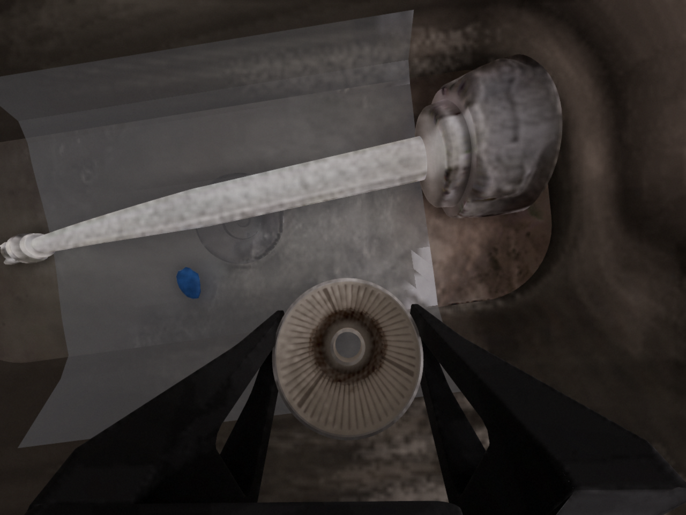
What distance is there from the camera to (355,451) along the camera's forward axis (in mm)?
135

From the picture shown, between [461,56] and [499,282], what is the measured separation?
16.3 centimetres

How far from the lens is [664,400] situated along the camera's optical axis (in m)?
0.12

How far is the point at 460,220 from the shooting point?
0.590 ft

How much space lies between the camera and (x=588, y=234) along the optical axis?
0.17 m

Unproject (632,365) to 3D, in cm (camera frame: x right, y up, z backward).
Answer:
(16.0, -5.9, -13.5)

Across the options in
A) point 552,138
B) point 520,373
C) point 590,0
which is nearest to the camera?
point 520,373

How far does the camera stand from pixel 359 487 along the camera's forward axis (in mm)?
124

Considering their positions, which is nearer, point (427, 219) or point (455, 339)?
point (455, 339)

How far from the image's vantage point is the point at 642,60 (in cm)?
13.2

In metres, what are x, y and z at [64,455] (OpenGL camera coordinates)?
(-0.170, -0.121, -0.149)

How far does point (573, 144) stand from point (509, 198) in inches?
3.66

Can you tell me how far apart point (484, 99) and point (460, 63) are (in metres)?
0.09

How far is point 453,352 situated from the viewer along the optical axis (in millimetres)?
71

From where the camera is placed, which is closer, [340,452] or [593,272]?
[340,452]

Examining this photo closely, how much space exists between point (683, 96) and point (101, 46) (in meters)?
0.32

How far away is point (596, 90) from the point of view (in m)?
0.16
